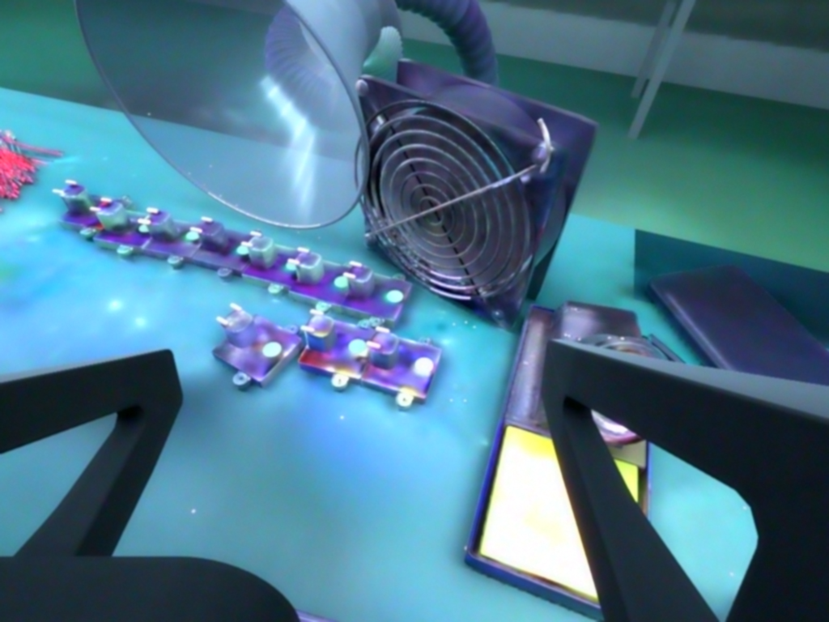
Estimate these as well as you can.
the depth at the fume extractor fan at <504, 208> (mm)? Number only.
241
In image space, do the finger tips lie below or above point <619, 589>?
above
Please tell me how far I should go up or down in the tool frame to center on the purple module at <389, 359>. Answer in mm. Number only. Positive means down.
66
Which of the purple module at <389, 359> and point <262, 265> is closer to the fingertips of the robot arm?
purple module at <389, 359>
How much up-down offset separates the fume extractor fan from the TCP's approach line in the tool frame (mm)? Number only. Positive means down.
-9
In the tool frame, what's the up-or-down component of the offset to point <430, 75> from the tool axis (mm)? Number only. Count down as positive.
-74
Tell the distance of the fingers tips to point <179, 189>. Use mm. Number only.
338
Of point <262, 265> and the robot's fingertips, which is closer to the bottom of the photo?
the robot's fingertips
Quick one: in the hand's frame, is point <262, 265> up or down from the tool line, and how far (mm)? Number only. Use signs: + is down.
36
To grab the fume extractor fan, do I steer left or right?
right
